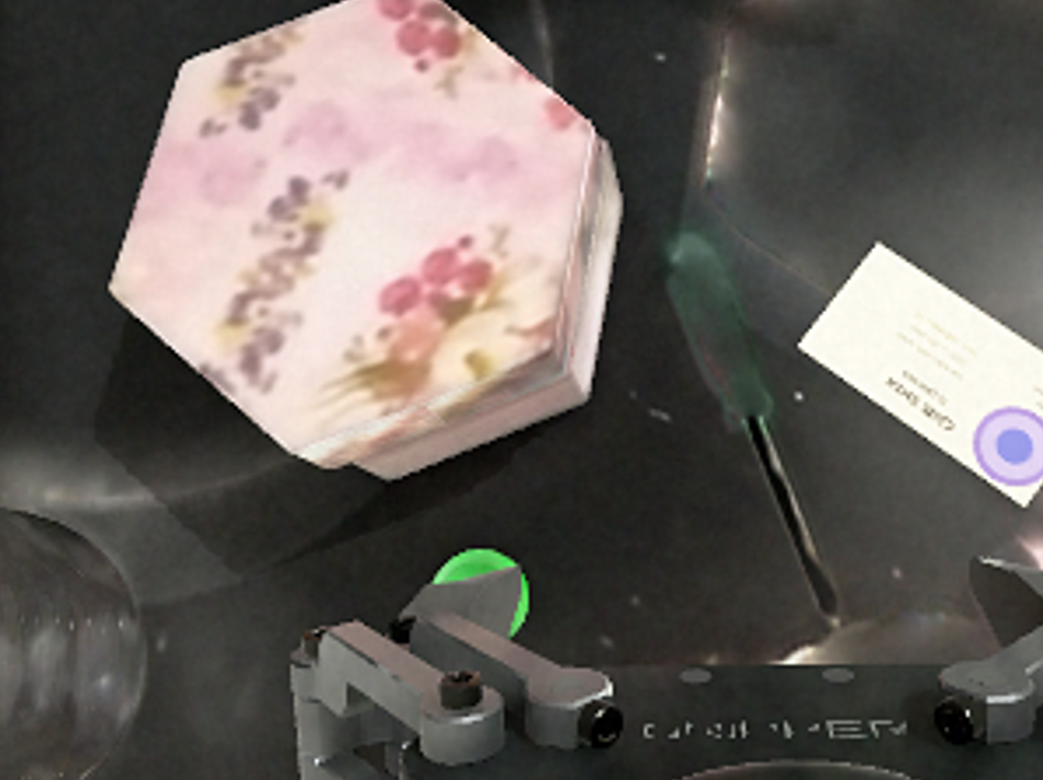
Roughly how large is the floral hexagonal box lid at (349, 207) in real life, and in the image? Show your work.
True size ≈ 15.6 cm
Edges: (185, 61), (547, 384)
Apparent size = √((547 - 185)² + (384 - 61)²) = 485 px
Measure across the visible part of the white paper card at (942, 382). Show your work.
True size ≈ 4.7 cm
Edges: (912, 426), (988, 318)
Apparent size = √((988 - 912)² + (426 - 318)²) = 132 px
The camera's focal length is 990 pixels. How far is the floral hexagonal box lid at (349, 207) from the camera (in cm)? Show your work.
Depth = focal length × true size / apparent size = 990 × 15.6 / 485 = 31.8 cm
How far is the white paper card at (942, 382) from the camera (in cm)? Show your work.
Depth = focal length × true size / apparent size = 990 × 4.7 / 132 = 35.2 cm
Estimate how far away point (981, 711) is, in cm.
11.6
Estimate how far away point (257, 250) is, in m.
0.293
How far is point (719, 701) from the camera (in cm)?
13.2
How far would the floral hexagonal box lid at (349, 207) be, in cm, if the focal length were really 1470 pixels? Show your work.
Depth = focal length × true size / apparent size = 1470 × 15.6 / 485 = 47.3 cm
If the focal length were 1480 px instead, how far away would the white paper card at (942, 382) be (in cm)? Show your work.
Depth = focal length × true size / apparent size = 1480 × 4.7 / 132 = 52.7 cm
